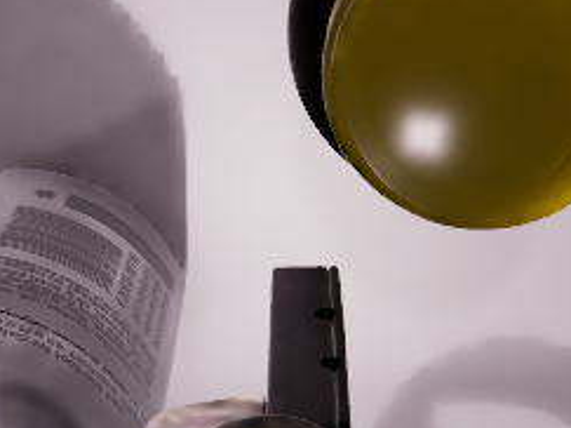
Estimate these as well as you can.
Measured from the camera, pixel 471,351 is 31.3 cm away.
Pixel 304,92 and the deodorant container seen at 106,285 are 6.9 cm apart.
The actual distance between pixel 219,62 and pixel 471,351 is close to 8.1 cm.
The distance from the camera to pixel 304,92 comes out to 21.0 cm.
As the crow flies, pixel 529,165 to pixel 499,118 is 0.7 cm.
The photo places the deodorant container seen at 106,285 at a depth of 26.1 cm.
